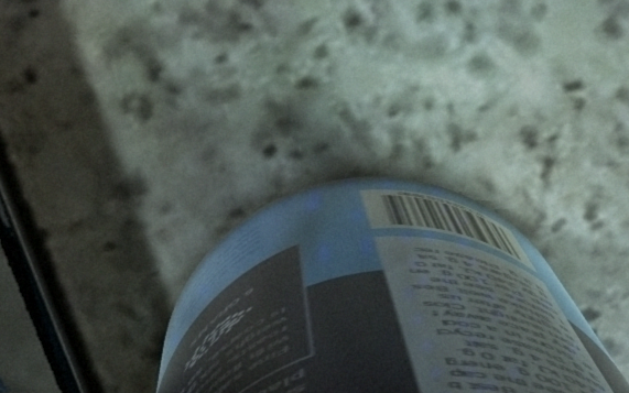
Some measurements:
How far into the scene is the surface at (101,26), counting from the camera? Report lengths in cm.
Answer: About 26cm.
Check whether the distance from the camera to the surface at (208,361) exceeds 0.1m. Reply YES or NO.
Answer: YES.
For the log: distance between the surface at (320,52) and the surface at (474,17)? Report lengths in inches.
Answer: About 1in.
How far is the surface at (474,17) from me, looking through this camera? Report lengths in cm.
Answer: About 26cm.
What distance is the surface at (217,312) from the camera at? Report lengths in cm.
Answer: About 23cm.
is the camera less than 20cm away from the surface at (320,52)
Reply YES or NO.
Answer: NO.
